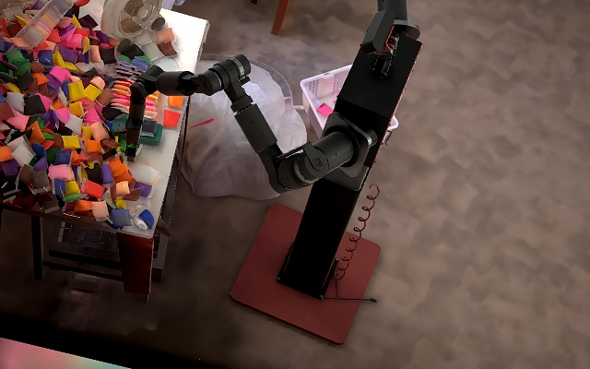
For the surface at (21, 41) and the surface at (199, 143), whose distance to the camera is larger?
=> The surface at (199, 143).
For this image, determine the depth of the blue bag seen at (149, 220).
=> 3.65 m.
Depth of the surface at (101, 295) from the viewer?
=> 4.36 m.
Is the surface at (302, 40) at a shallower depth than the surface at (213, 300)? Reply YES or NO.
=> NO.
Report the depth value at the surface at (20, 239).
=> 4.43 m.
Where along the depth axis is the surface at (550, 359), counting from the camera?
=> 4.52 m.
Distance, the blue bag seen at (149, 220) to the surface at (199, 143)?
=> 0.88 m.
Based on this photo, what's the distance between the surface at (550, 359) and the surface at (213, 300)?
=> 1.32 m.
